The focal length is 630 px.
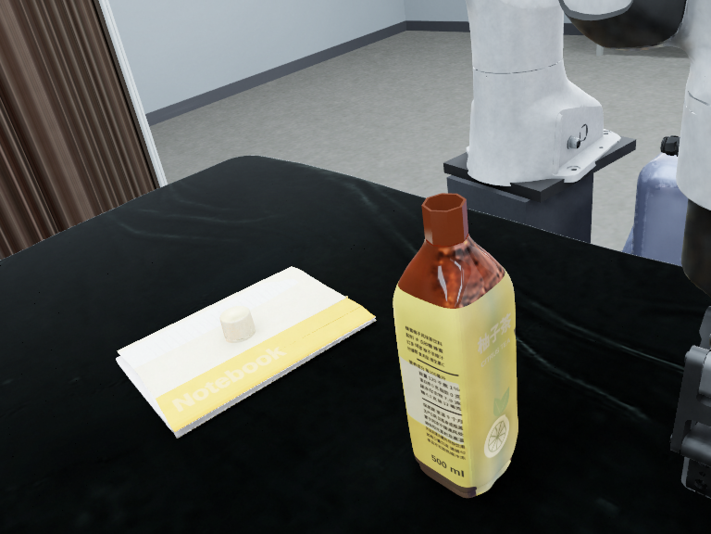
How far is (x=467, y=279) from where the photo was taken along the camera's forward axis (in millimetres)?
351

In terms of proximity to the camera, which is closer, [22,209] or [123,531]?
[123,531]

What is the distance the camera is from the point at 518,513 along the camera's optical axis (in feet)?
1.352

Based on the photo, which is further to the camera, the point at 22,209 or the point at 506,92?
the point at 22,209

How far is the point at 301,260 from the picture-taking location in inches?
29.33

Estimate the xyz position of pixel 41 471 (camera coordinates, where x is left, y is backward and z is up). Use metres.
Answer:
(0.253, -0.510, -0.164)

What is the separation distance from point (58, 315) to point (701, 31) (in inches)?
26.78

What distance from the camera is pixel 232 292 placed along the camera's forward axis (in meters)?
0.706

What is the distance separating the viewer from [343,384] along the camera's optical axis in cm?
54.6

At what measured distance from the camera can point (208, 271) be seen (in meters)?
0.757

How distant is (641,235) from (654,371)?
13.60 inches

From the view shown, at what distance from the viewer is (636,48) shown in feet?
1.041

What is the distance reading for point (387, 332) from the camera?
601mm

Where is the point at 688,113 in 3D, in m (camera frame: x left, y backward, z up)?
(-0.147, -0.280, 0.068)

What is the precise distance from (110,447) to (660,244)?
2.172 feet

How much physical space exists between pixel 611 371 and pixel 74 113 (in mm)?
1284

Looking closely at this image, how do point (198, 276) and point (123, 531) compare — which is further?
point (198, 276)
